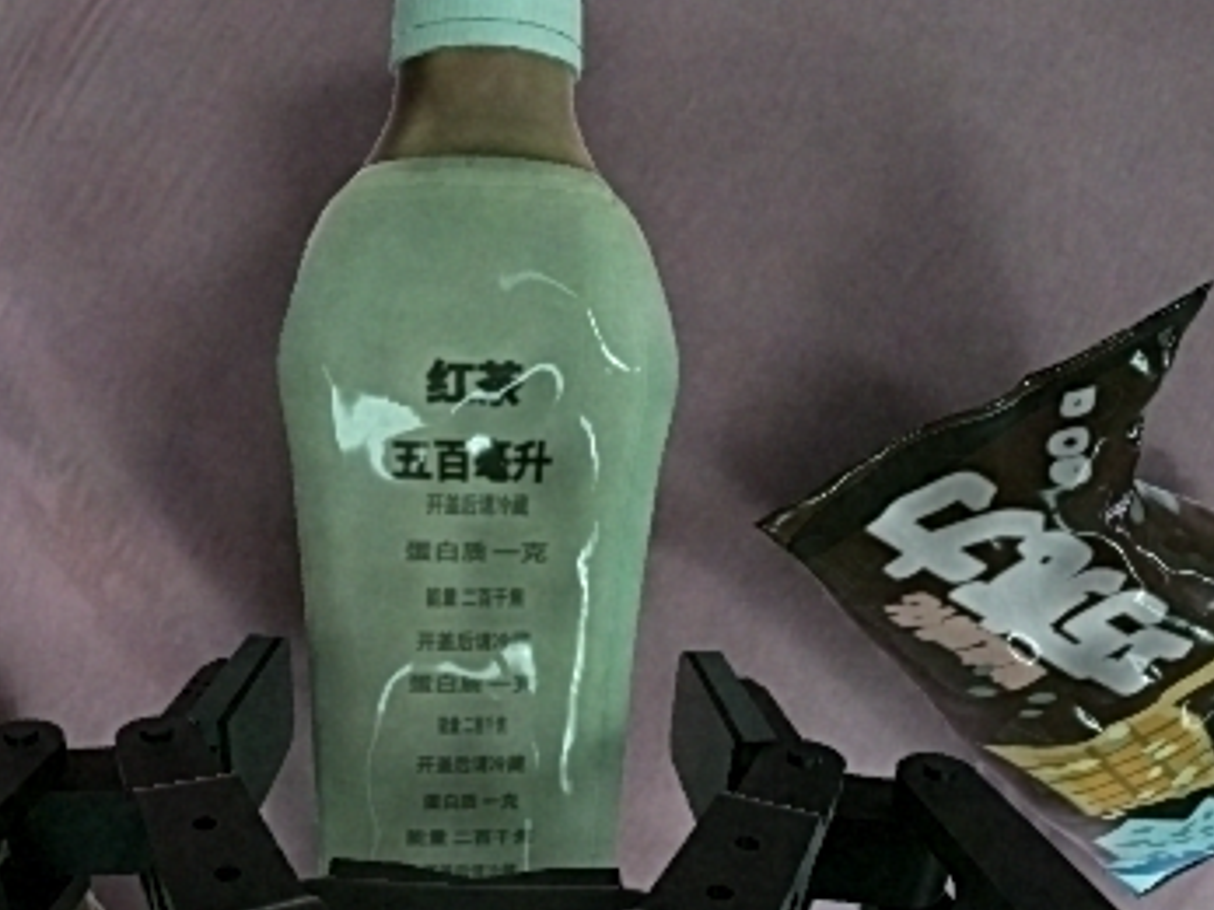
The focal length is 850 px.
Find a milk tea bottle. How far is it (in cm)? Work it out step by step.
Pixel: (439, 740)
Endpoints: (294, 476), (664, 446)
Span in pixels = √((664 - 294)² + (476 - 446)²) = 371 px
True span ≈ 5.1 cm
Distance from the camera = focal length × true span / span in pixels = 850 × 5.1 / 371 = 11.7 cm
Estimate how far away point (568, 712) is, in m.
0.12
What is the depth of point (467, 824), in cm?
11.9
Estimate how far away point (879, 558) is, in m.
0.15
